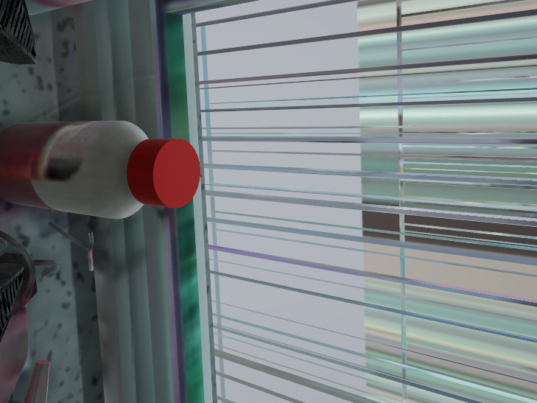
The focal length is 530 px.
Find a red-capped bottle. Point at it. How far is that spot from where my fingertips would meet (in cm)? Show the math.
Where the fingertips would meet: at (28, 163), depth ≈ 19.8 cm
Red-capped bottle: at (22, 165), depth ≈ 26.4 cm
Forward = object depth − fingertip depth = 26.4 − 19.8 = 6.6 cm
Right of the fingertips ≈ -2.6 cm
Down from the fingertips ≈ 0.2 cm
Distance = √(forward² + right² + down²) = √(6.6² + (-2.6)² + 0.2²) = 7.1 cm
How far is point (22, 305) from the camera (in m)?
0.29
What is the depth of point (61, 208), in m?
0.26
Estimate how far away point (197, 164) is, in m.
0.24
